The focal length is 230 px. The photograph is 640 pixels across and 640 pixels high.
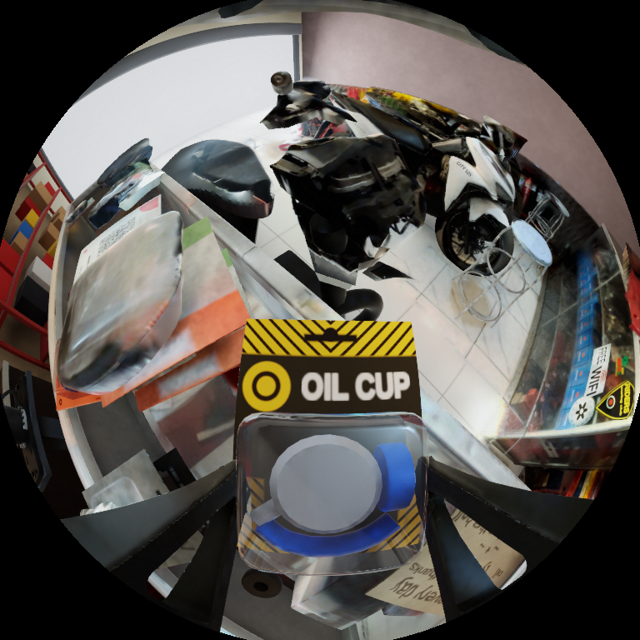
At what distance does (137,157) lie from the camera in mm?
379

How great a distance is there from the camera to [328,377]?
10.1cm

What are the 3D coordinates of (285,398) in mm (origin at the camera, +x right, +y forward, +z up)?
(-15, 96, -35)

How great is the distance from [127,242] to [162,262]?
0.171 ft

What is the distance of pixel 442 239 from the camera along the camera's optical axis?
4.843ft

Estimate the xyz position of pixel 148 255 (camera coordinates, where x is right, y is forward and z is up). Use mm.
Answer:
(-109, 111, 41)

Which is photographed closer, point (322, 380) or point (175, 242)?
point (322, 380)

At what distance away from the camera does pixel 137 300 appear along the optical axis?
0.316 ft

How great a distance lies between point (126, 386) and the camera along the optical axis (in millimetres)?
120

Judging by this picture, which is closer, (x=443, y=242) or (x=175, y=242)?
(x=175, y=242)

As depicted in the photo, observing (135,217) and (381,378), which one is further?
(135,217)

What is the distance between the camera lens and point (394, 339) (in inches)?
4.31

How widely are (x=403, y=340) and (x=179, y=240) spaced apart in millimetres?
151

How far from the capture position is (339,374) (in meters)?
0.10

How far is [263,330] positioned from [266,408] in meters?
0.04

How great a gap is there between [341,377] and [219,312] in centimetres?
9.8

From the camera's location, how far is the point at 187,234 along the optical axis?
6.97 inches
